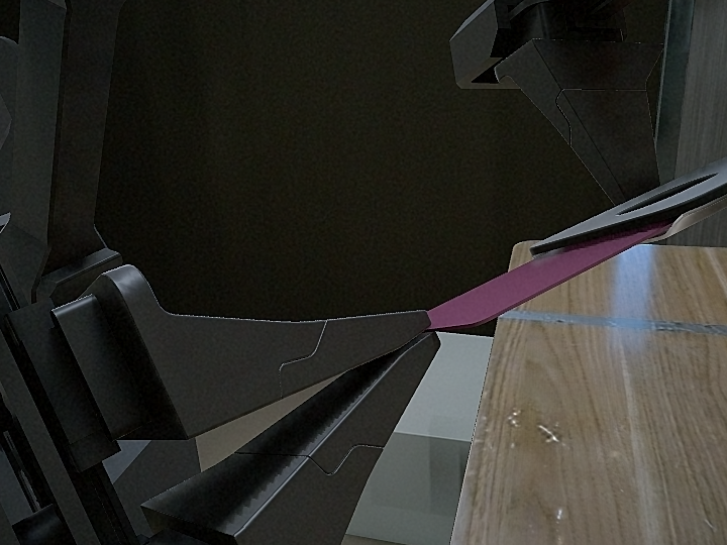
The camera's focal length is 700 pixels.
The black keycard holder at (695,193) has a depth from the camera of 170 mm.
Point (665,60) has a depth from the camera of 1879 mm.
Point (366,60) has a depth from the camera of 2018 mm.
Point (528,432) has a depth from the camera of 508 mm.
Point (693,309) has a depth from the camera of 676 mm.
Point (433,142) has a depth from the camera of 2080 mm.
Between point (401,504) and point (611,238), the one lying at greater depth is point (401,504).
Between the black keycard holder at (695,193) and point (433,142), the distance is 1949 mm.
